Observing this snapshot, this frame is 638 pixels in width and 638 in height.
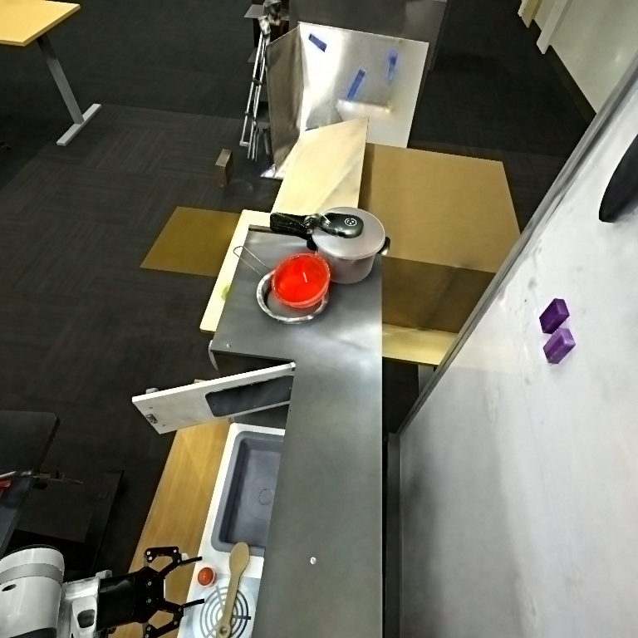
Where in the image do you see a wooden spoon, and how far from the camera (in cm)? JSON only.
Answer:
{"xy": [240, 564], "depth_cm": 76.1}

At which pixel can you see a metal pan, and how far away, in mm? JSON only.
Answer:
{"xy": [272, 306], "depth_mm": 694}

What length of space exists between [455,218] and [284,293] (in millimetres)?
781

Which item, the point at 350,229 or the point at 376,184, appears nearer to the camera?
the point at 350,229

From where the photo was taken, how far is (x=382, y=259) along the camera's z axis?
3.661 feet

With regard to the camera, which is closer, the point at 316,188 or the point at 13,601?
the point at 13,601

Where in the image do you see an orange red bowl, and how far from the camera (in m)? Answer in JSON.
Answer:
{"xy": [304, 275], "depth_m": 0.716}

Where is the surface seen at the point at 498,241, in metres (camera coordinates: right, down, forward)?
(0.558, -0.241, 1.173)

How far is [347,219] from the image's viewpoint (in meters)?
0.688

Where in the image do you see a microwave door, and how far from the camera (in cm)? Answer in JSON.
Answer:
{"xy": [183, 413], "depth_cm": 66.7}

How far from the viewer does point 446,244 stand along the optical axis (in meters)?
1.149

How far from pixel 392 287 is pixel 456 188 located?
450 mm

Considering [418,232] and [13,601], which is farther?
[418,232]

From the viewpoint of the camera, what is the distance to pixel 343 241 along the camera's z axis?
0.676m

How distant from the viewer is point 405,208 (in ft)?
4.068

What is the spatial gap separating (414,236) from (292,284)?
597mm

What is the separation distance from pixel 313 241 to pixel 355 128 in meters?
0.862

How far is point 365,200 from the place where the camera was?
1.250m

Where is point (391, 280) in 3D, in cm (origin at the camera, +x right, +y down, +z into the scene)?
(22.7, -12.1, 118.0)

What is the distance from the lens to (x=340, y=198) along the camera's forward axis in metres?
1.109

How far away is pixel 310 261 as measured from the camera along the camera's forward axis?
696 millimetres
